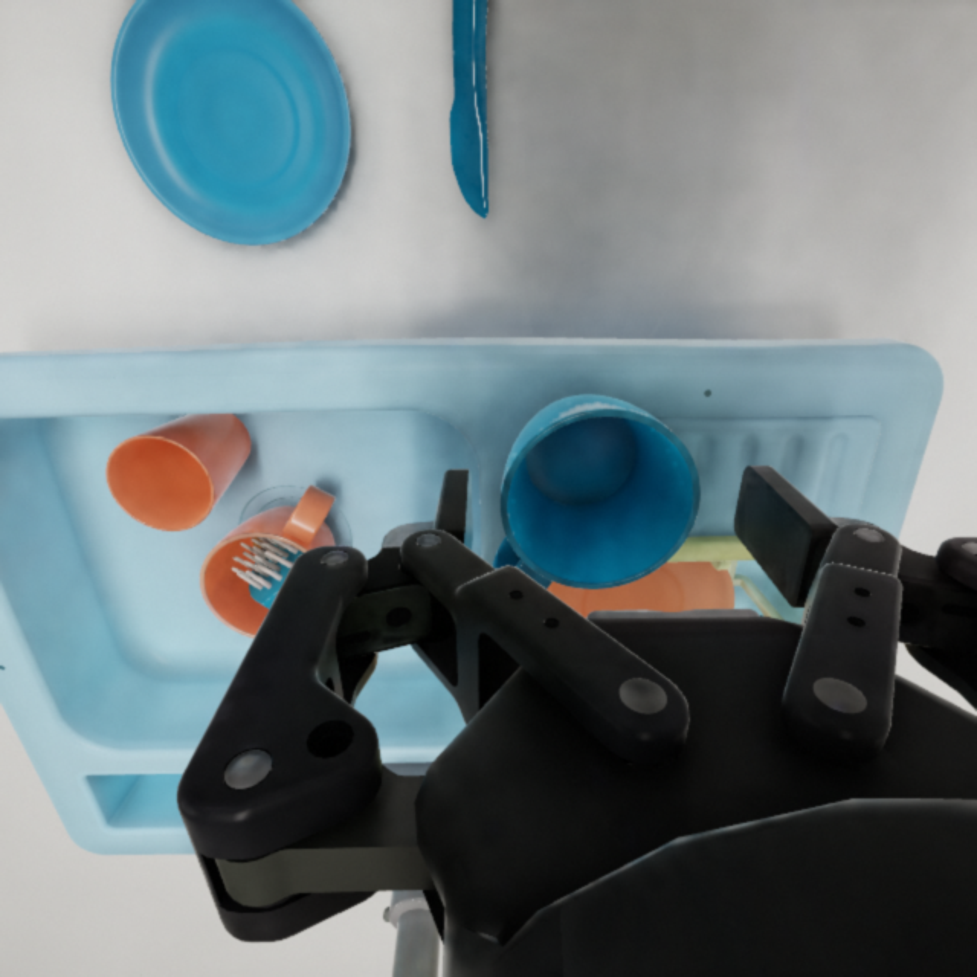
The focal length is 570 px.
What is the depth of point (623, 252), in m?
0.273
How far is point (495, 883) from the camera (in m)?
0.060
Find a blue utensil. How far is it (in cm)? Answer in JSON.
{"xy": [464, 125], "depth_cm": 24.9}
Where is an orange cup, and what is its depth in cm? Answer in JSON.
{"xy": [179, 460], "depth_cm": 26.3}
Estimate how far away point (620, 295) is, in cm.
28.1
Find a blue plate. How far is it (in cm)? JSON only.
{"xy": [269, 104], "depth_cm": 24.4}
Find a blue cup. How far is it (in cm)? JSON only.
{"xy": [619, 501], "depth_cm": 20.6}
